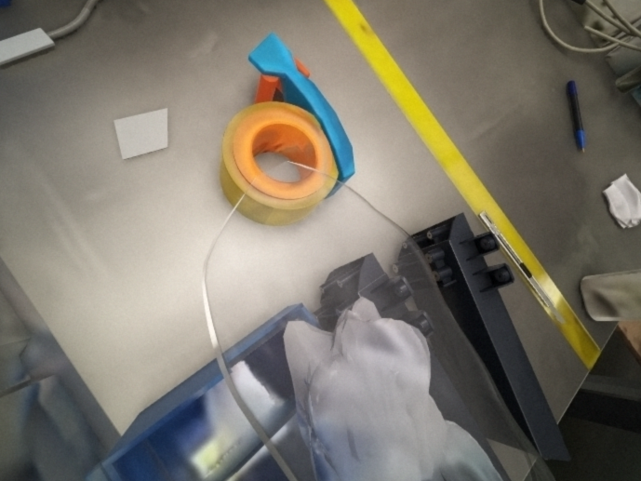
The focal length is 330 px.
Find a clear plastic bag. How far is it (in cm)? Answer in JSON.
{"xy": [336, 403], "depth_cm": 13.0}
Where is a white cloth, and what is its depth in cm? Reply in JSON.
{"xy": [624, 207], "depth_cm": 51.2}
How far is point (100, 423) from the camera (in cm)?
23.4
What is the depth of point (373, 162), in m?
0.38
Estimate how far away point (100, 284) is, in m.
0.26
